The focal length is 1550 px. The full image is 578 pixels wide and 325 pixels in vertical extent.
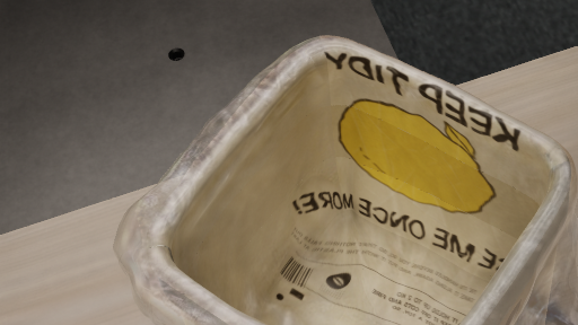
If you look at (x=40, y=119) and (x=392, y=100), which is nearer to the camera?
(x=392, y=100)

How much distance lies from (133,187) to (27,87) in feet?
0.437

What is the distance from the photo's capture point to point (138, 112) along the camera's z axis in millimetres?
1180

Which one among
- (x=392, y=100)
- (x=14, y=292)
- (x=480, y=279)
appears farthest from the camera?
(x=14, y=292)

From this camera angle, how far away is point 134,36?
1222 millimetres

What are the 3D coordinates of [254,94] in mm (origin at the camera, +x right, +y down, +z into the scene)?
(-17, -33, 756)

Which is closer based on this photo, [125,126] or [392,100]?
[392,100]

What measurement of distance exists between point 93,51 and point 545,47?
0.603 meters

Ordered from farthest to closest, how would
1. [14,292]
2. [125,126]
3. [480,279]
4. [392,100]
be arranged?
[125,126] → [14,292] → [480,279] → [392,100]

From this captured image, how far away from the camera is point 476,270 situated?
82.5 centimetres

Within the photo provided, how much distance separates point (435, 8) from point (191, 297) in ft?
3.402

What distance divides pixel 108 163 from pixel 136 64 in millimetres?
92

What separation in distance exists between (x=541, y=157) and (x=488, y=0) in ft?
3.229

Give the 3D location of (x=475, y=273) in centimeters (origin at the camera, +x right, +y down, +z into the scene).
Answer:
(9.9, 5.9, 82.7)

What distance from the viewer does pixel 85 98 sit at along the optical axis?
1.193 metres

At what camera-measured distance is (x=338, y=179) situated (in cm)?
84.3

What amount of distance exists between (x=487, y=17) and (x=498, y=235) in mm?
902

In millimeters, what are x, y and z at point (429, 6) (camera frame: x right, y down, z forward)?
(153, -170, 1693)

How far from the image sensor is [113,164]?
3.791 ft

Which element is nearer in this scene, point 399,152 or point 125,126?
point 399,152

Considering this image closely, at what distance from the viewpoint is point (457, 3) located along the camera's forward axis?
169.0cm

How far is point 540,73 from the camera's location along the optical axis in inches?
36.49

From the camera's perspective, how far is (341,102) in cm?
80.0
